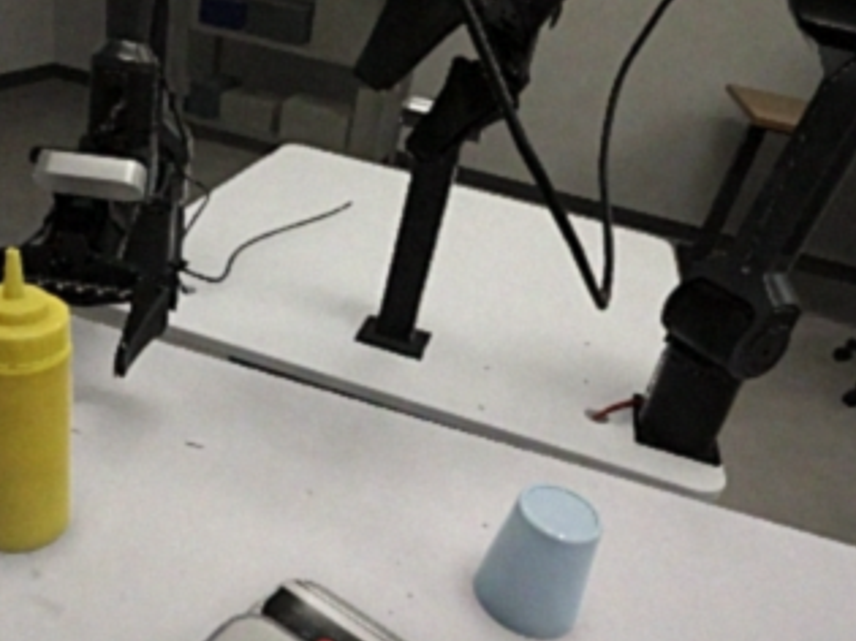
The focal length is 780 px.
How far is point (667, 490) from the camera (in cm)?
71.3
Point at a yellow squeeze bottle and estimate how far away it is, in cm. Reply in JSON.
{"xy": [14, 400], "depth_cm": 45.0}
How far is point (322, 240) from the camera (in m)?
1.060
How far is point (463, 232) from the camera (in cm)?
117.8
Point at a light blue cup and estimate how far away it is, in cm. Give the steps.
Position in the image: (542, 598)
Endpoints: (515, 632), (557, 486)
Size in the image = sqrt((557 - 515)**2 + (632 - 486)**2) = 152 px
Actual size ~ 10.0 cm
Distance from the camera = focal length * actual size / size in the image = 780 * 10.0 / 152 = 51.3 cm
